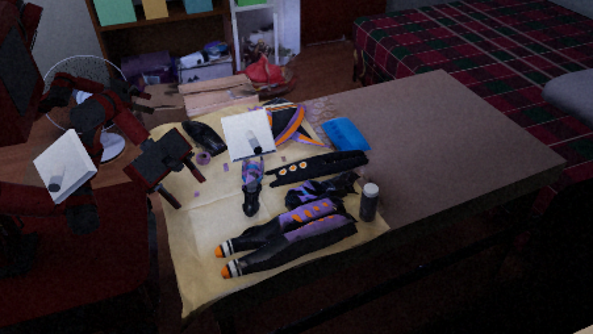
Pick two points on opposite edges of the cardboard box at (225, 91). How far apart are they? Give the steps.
Real size ~ 26.9 cm
Opposite edges: (184, 102), (252, 85)
Apparent size = sqrt((252 - 184)**2 + (102 - 85)**2) = 70 px
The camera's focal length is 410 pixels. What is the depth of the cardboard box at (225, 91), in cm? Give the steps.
Depth = focal length * real size / apparent size = 410 * 26.9 / 70 = 157.6 cm
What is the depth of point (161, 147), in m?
0.992
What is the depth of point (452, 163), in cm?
127.9
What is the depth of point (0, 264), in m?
1.372
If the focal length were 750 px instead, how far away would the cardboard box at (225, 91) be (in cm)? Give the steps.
Depth = focal length * real size / apparent size = 750 * 26.9 / 70 = 288.2 cm
